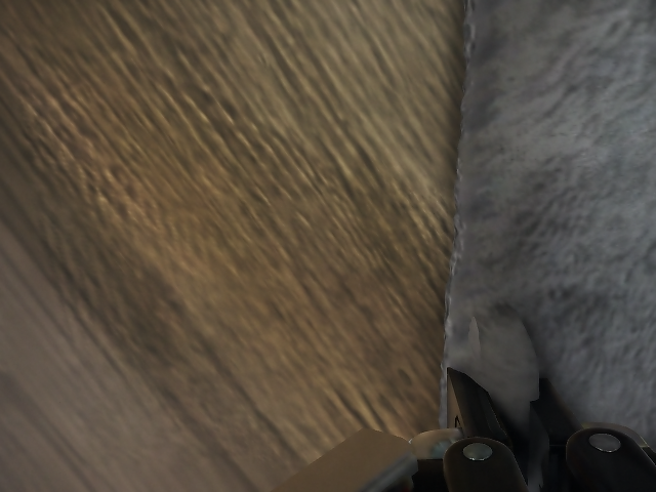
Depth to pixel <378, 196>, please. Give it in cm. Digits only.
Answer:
16.7
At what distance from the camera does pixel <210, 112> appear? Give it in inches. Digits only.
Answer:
6.5
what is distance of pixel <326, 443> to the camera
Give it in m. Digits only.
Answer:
0.184
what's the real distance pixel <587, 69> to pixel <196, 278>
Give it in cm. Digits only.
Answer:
10.3
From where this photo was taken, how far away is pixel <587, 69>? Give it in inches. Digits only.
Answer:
5.3
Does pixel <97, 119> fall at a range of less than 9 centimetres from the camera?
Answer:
No.
